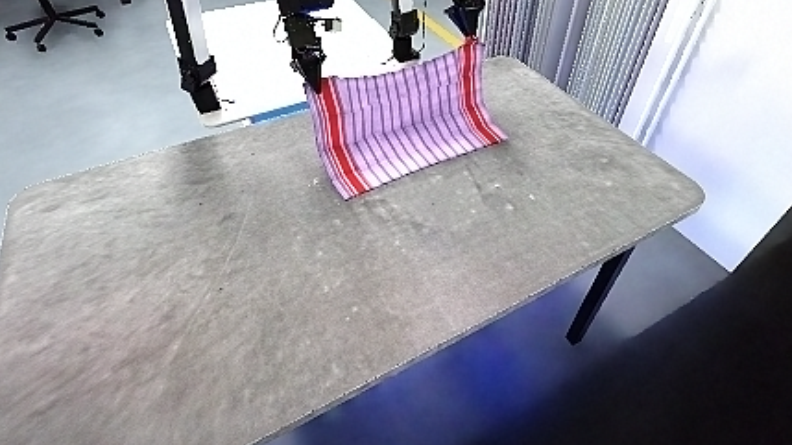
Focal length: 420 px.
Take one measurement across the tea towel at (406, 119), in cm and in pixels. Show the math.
Physical size: about 24.4 cm
Endpoints: (393, 70), (420, 169)
Apparent size = sqrt((420 - 393)^2 + (169 - 70)^2) = 103 px
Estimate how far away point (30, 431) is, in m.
0.604
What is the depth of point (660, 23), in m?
1.613
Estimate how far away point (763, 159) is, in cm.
145.8
